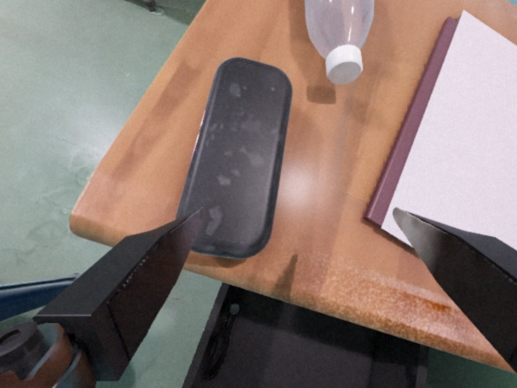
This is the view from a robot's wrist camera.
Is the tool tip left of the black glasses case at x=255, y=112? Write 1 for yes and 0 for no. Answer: 0
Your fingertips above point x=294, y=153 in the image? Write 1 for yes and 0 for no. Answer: 0.
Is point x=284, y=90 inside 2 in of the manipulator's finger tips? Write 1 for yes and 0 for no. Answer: 0
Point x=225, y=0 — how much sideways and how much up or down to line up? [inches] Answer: 2.5 in left, then 5.8 in up.
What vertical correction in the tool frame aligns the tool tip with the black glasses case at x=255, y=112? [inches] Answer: 1.6 in up.
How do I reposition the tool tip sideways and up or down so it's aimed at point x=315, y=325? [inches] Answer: 2.3 in right, then 13.2 in down.
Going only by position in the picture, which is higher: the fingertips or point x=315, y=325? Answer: The fingertips.
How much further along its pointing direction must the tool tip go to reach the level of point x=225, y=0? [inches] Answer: About 7.0 in.
